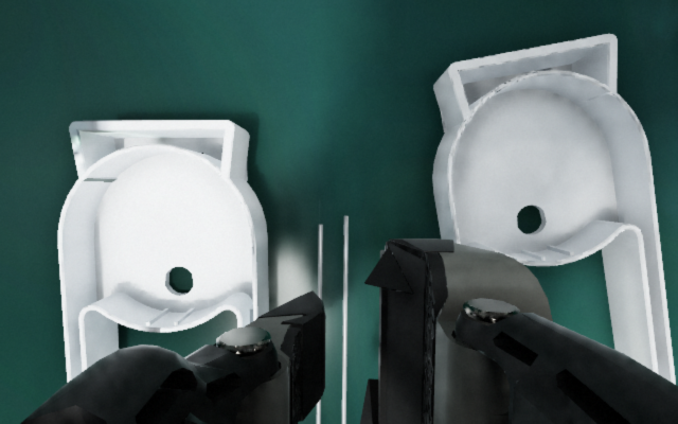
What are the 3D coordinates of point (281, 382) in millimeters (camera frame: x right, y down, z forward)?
(-8, 25, 53)

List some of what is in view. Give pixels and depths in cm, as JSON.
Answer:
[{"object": "rod", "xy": [346, 231], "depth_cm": 12.7}]

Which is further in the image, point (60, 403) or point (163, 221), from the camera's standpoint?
point (163, 221)

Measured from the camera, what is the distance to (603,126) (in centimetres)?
12.1

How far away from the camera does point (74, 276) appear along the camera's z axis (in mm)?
118

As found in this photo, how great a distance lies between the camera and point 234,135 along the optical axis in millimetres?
111

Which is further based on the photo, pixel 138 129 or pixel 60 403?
pixel 138 129

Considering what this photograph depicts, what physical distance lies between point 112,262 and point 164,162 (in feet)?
0.131

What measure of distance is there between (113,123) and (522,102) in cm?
13.1

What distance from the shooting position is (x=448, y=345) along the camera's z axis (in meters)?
0.055

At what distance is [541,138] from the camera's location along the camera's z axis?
124 millimetres

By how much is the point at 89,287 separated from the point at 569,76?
169 millimetres

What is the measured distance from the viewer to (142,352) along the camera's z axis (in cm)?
3.4

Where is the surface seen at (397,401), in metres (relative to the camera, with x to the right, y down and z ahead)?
(0.013, 0.042, 0.080)

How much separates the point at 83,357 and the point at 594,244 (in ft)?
0.542

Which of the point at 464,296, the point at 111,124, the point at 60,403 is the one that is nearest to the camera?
the point at 60,403

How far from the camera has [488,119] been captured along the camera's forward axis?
0.123m

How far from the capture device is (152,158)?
0.125 metres
